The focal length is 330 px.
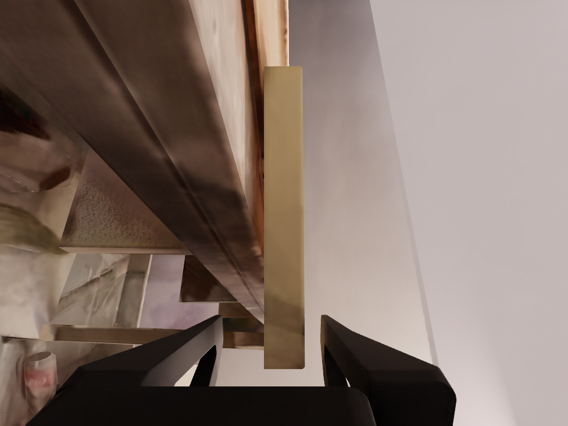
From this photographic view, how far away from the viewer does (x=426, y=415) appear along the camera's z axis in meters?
0.078

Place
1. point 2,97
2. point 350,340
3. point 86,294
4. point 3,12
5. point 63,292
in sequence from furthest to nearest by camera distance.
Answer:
point 86,294 > point 63,292 > point 2,97 > point 350,340 > point 3,12

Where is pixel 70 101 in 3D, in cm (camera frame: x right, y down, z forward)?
(-5.4, -2.8, 8.5)

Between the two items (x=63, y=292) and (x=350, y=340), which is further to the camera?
(x=63, y=292)

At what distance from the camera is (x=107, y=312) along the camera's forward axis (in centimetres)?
137.0

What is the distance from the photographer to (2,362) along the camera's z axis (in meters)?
0.877

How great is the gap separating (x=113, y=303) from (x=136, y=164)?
4.990 ft

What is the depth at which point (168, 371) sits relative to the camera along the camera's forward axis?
91mm

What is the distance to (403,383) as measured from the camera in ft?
0.247

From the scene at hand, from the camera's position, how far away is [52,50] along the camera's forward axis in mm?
71

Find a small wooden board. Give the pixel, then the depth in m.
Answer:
(287, 317), 0.144 m

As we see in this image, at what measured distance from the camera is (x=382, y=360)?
0.086 m

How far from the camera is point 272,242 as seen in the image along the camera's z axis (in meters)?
0.147

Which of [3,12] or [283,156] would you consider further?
[283,156]

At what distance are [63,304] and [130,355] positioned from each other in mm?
1256

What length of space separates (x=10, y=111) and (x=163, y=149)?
2.713 feet

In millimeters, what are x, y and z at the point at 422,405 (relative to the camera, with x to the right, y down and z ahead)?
(32, 44, 77)

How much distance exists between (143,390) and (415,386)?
0.060 meters
